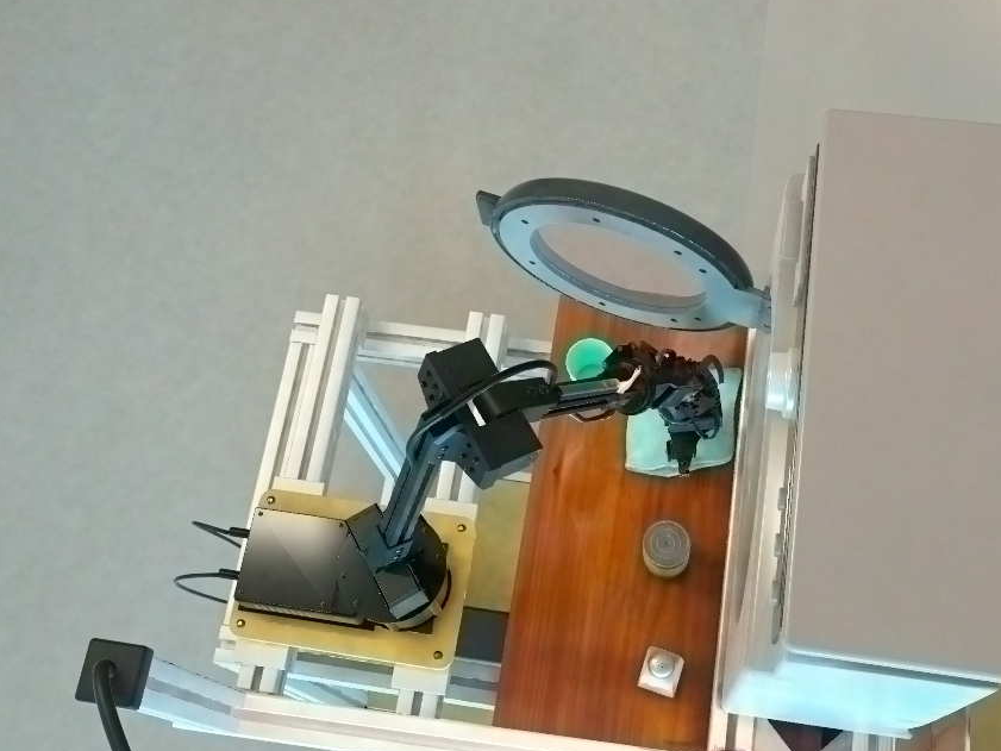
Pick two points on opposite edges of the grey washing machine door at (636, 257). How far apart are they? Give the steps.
Physical size ≈ 27.3 cm
Endpoints: (477, 204), (761, 299)
Apparent size = √((761 - 477)² + (299 - 204)²) = 299 px
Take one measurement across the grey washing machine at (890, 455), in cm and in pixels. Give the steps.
Physical size ≈ 48.5 cm
Endpoints: (865, 732), (922, 116)
Apparent size = √((922 - 865)² + (732 - 116)²) = 619 px
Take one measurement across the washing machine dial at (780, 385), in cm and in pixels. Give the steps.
Physical size ≈ 4.0 cm
Endpoints: (778, 410), (784, 353)
Apparent size = √((784 - 778)² + (410 - 353)²) = 57 px
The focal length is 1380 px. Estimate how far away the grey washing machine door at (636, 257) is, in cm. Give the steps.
Distance from the camera = focal length × physical size / apparent size = 1380 × 27.3 / 299 = 126.0 cm
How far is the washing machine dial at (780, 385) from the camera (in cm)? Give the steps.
Distance from the camera = focal length × physical size / apparent size = 1380 × 4.0 / 57 = 96.8 cm
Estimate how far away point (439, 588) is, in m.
1.229
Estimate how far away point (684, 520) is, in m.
1.368
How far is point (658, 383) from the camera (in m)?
1.166
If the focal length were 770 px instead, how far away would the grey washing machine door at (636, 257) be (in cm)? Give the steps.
Distance from the camera = focal length × physical size / apparent size = 770 × 27.3 / 299 = 70.3 cm
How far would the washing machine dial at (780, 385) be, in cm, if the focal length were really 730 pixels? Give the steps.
Distance from the camera = focal length × physical size / apparent size = 730 × 4.0 / 57 = 51.2 cm
